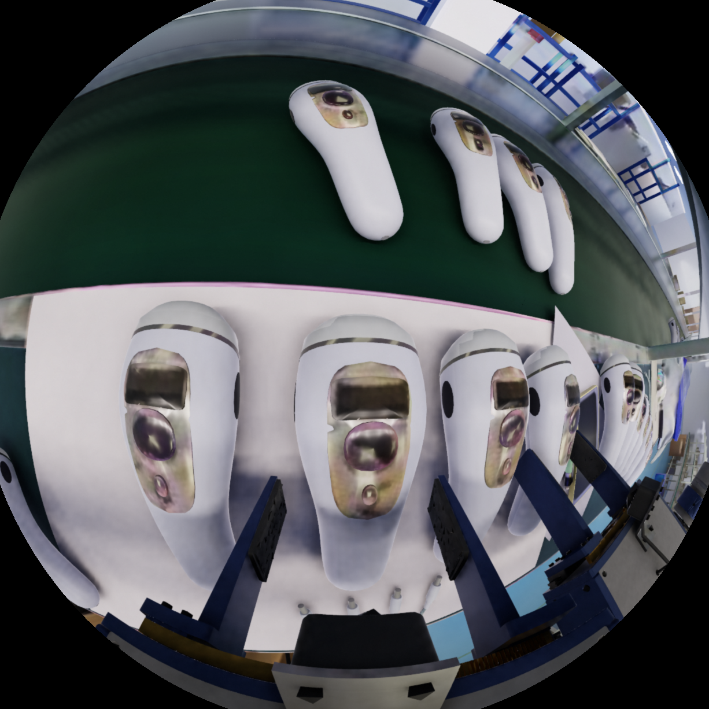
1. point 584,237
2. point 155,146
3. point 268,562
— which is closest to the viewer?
point 268,562

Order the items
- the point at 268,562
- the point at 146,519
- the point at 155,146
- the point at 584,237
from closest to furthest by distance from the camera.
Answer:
the point at 268,562
the point at 146,519
the point at 155,146
the point at 584,237

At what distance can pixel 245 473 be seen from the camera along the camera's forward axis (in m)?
0.146

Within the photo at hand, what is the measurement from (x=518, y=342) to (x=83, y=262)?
0.400 metres

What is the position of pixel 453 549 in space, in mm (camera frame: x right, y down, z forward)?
(41, 82, 83)

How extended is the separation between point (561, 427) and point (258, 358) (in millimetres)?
230

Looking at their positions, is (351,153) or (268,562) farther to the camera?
(351,153)

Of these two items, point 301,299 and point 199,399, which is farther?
point 301,299

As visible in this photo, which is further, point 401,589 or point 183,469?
point 401,589

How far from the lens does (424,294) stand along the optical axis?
0.198 m

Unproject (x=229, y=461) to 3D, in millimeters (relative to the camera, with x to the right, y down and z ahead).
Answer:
(-60, 51, 108)

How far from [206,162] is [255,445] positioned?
0.778 feet

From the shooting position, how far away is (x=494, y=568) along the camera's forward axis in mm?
62

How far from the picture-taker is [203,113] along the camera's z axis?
16.0 cm

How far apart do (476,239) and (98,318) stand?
1.059 ft

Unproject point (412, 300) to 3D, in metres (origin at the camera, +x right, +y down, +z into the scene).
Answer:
(0.043, -0.040, 0.189)

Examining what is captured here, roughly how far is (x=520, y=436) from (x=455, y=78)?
66.7 centimetres

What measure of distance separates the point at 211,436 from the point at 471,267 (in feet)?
0.782

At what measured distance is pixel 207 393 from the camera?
9.8 cm

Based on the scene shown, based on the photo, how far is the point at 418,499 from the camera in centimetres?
17.6

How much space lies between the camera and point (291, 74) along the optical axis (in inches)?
7.59

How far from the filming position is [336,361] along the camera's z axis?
11.9 centimetres

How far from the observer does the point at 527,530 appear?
0.169 metres
